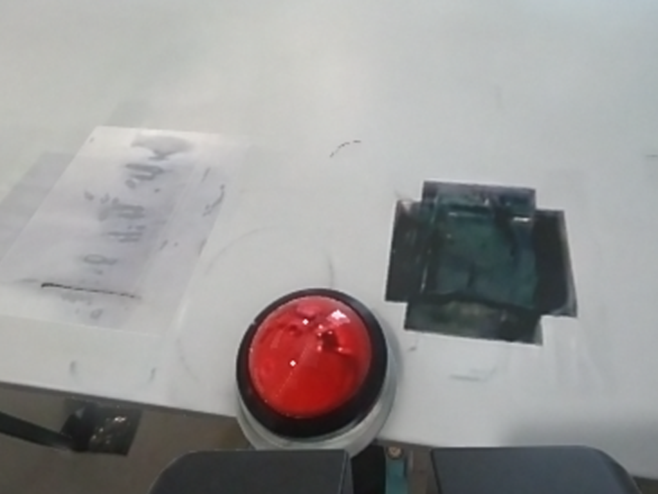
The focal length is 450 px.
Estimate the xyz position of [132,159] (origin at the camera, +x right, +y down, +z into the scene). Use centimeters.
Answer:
(-19.7, -9.2, 48.5)

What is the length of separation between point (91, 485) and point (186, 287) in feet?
2.884

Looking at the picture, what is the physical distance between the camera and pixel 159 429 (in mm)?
1077

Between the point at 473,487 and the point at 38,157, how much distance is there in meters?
0.568

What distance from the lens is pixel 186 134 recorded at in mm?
498

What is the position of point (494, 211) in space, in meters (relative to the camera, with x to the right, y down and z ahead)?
(0.155, -0.033, 0.395)

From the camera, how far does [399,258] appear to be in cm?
38.1

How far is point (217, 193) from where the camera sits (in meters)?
0.446

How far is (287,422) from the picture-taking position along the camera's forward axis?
0.283 m

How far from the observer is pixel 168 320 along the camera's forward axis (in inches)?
14.85

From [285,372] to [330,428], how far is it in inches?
1.74

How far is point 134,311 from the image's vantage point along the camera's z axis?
38.6cm

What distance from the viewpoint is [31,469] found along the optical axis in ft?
3.511

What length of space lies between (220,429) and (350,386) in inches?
34.41
